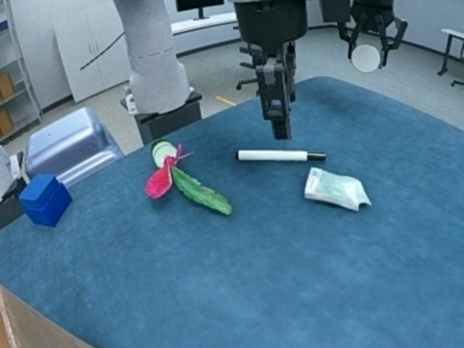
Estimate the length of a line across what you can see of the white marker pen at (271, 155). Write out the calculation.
Actual size: about 11.4 cm
Endpoints: (235, 154), (307, 156)
Apparent size = sqrt((307 - 235)^2 + (156 - 154)^2) = 72 px
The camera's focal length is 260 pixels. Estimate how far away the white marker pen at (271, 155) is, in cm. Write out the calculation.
Distance = focal length * actual size / apparent size = 260 * 11.4 / 72 = 41.2 cm
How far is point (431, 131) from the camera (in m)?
0.50
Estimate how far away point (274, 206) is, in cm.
34.6
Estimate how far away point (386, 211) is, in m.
0.33
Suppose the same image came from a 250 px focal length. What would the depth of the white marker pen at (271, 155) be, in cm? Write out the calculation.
Distance = focal length * actual size / apparent size = 250 * 11.4 / 72 = 39.6 cm
